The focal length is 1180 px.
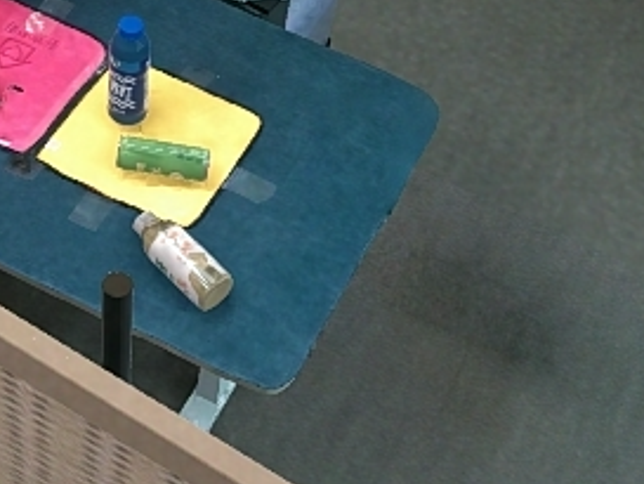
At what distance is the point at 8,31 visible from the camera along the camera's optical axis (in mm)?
2093

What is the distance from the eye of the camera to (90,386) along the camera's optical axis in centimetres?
62.3

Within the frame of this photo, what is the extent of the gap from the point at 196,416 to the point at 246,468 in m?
1.919

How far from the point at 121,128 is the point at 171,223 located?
0.851 feet

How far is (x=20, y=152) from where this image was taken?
6.370 feet

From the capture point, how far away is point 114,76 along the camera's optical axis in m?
1.924

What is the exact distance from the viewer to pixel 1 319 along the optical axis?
637 mm

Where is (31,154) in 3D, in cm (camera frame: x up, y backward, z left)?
(14.3, -194.4, 47.7)

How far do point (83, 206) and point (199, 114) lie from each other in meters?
0.279

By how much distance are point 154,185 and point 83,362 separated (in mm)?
1335

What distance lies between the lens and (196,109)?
2.058 meters

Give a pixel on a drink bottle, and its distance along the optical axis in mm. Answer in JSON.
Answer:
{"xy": [215, 284], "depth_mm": 1780}

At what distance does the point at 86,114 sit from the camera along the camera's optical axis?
2.012 m

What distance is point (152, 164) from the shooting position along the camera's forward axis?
6.297 ft

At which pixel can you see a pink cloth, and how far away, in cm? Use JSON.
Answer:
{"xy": [38, 57], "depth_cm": 206.9}

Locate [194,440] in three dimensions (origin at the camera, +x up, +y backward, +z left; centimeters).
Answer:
(-10.3, -61.4, 6.7)

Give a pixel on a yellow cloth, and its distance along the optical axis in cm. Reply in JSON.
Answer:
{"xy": [230, 126], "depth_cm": 204.8}
